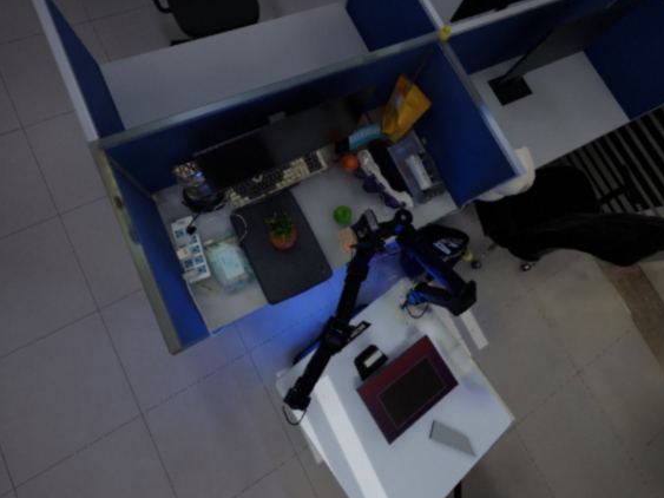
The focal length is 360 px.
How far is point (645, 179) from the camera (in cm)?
226.2
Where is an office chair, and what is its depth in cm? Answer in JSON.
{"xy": [565, 202], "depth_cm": 212.3}
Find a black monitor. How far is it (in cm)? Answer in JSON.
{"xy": [214, 161], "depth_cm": 106.6}
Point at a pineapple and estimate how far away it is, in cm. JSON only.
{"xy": [282, 236], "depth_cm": 131.0}
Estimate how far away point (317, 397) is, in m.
1.353
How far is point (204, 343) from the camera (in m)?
1.994
